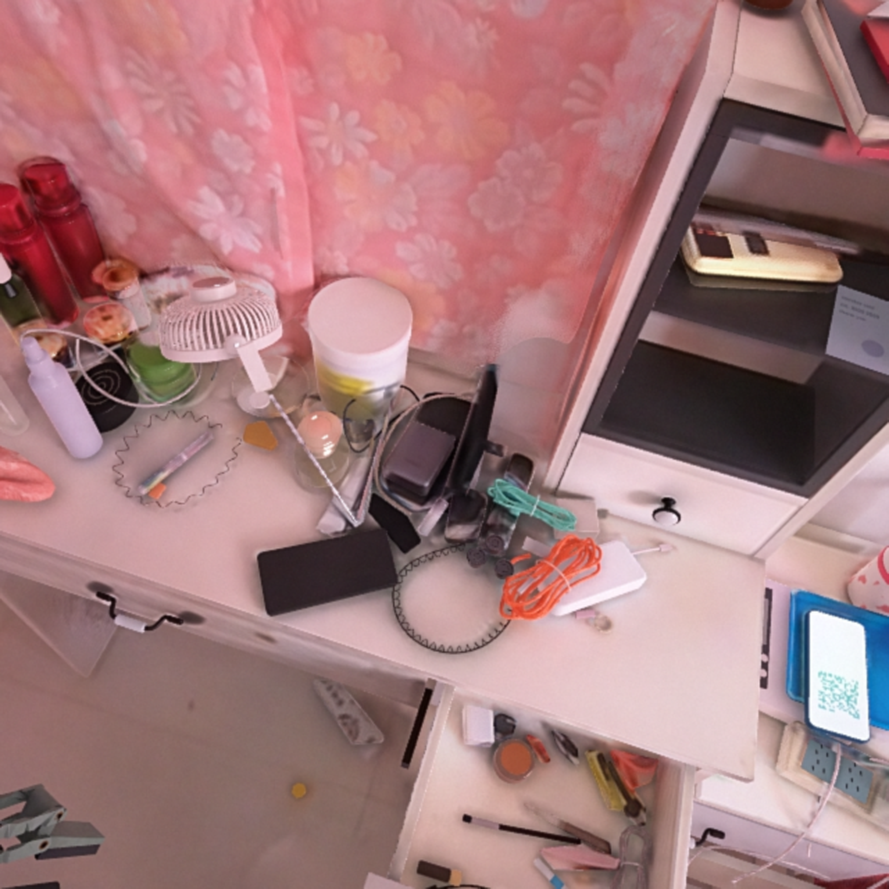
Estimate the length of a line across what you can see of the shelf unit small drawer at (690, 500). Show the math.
Actual span ≈ 23.7 cm
Endpoints: (566, 464), (780, 527)
Span in the image = sqrt((780 - 566)^2 + (527 - 464)^2) = 223 px
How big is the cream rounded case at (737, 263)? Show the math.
Actual span ≈ 13.5 cm
Endpoints: (679, 254), (840, 280)
Span in the image = sqrt((840 - 679)^2 + (280 - 254)^2) = 163 px
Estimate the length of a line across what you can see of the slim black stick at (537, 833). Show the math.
Actual span ≈ 12.9 cm
Endpoints: (462, 818), (580, 843)
Span in the image = sqrt((580 - 462)^2 + (843 - 818)^2) = 121 px
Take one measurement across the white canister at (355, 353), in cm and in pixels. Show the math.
Actual span ≈ 13.9 cm
Endpoints: (350, 397), (364, 277)
Span in the image = sqrt((364 - 350)^2 + (397 - 277)^2) = 121 px
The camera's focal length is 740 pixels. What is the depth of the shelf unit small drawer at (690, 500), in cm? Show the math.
Depth = focal length * actual span / span in the image = 740 * 23.7 / 223 = 78.6 cm
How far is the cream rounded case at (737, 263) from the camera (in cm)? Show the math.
Depth = focal length * actual span / span in the image = 740 * 13.5 / 163 = 61.3 cm
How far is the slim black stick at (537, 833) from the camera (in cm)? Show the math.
Depth = focal length * actual span / span in the image = 740 * 12.9 / 121 = 78.9 cm
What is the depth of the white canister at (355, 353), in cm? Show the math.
Depth = focal length * actual span / span in the image = 740 * 13.9 / 121 = 85.0 cm
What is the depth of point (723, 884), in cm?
107.9
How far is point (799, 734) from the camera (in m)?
0.87
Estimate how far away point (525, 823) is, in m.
0.81
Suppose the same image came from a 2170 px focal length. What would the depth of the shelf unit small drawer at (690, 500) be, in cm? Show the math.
Depth = focal length * actual span / span in the image = 2170 * 23.7 / 223 = 230.6 cm
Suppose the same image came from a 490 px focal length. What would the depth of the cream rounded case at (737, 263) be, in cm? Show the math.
Depth = focal length * actual span / span in the image = 490 * 13.5 / 163 = 40.6 cm
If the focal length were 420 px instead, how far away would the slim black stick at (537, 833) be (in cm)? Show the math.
Depth = focal length * actual span / span in the image = 420 * 12.9 / 121 = 44.8 cm
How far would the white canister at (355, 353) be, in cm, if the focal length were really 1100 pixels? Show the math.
Depth = focal length * actual span / span in the image = 1100 * 13.9 / 121 = 126.4 cm
